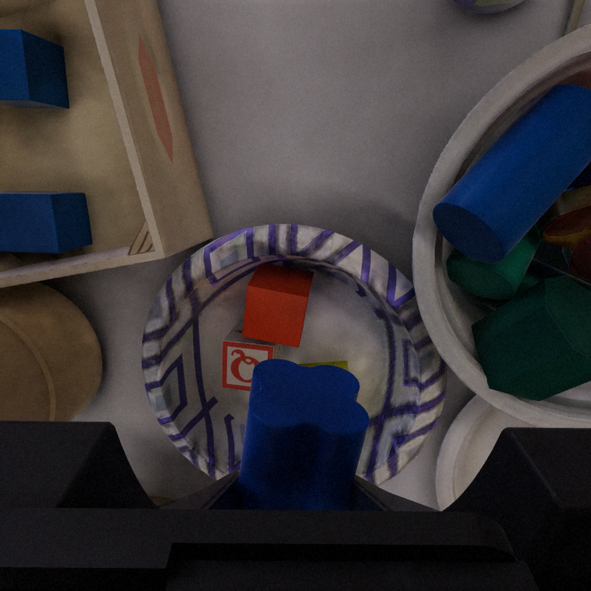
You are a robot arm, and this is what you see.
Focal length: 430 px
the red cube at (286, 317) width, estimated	29 mm
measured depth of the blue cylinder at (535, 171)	136 mm
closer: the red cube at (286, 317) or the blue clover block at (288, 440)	the blue clover block
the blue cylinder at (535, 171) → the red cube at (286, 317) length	116 mm
